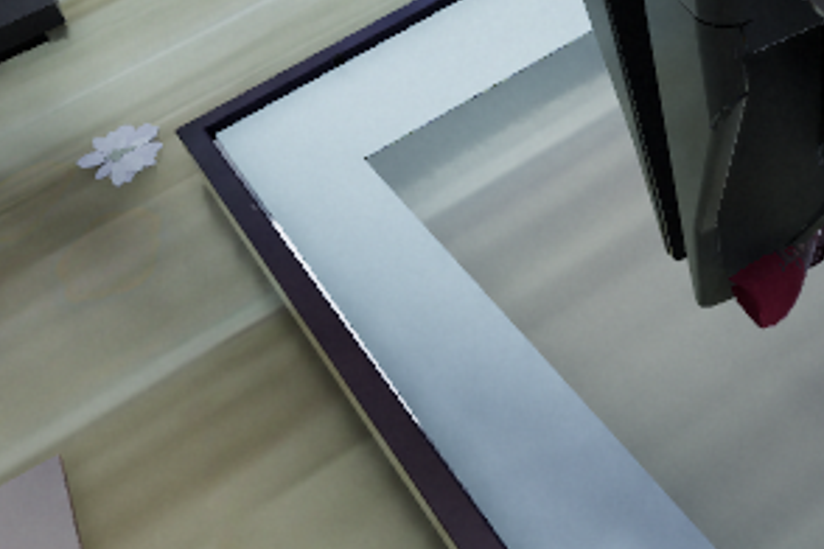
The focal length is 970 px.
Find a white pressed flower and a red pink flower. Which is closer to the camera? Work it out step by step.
White pressed flower: pixel (113, 152), depth ≈ 36.6 cm
Red pink flower: pixel (769, 301), depth ≈ 16.8 cm
Depths: 16.8 < 36.6
Answer: red pink flower
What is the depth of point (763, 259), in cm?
16.8
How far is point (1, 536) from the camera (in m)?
0.25
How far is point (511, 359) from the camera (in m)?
0.23
